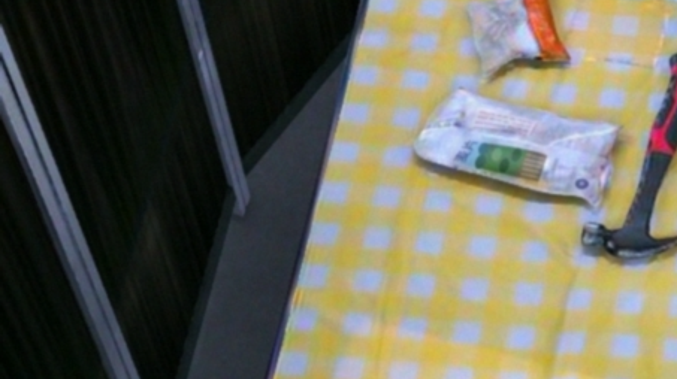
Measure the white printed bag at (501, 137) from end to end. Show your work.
True size: about 21.1 cm
Endpoints: (428, 118), (612, 166)
Size in pixels = sqrt((612 - 428)^2 + (166 - 118)^2) = 190 px
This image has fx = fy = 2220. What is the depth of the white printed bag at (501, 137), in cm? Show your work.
Depth = focal length * true size / size in pixels = 2220 * 21.1 / 190 = 246.5 cm
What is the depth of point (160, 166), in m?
2.913
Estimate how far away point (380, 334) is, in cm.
229.4
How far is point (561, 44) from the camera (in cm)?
249.1
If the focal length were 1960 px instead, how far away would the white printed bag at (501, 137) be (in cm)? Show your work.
Depth = focal length * true size / size in pixels = 1960 * 21.1 / 190 = 217.7 cm
